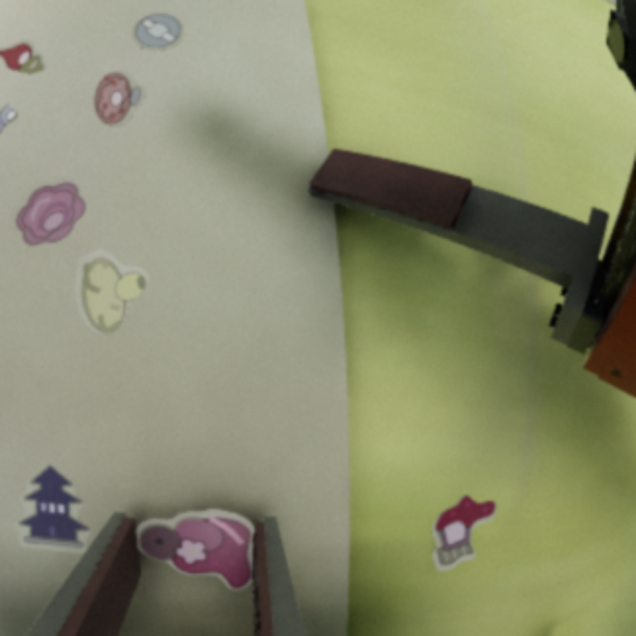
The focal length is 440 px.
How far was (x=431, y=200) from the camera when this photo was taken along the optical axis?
0.440 ft

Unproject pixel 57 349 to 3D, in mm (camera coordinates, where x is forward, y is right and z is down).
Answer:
(124, -83, 9)

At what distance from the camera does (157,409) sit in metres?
0.131

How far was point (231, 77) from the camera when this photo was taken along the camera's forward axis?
158 millimetres

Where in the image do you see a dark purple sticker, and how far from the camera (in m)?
(57, 499), 0.117 m

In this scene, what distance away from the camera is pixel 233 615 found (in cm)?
12.7

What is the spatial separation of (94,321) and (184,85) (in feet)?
0.322

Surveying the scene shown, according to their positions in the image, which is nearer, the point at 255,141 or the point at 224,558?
the point at 224,558

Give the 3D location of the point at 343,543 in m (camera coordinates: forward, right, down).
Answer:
(0.142, 0.011, 0.078)

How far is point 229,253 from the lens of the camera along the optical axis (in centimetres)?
14.6

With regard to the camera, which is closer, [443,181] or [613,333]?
[613,333]

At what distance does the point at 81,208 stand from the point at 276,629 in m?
0.137

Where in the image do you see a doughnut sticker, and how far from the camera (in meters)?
(126, 96), 0.143 meters

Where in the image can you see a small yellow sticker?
(94, 276)

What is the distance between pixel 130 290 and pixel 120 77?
0.291 ft

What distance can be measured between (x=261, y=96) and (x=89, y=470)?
152 mm

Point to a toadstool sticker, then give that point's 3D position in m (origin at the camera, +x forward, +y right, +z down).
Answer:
(458,546), at (0.154, 0.059, 0.088)

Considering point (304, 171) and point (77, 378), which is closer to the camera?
point (77, 378)

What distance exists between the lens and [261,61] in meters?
0.164

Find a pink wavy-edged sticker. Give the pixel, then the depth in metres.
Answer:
(51, 198), 0.130 metres

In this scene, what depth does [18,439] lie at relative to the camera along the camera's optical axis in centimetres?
11.6

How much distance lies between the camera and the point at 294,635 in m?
0.062
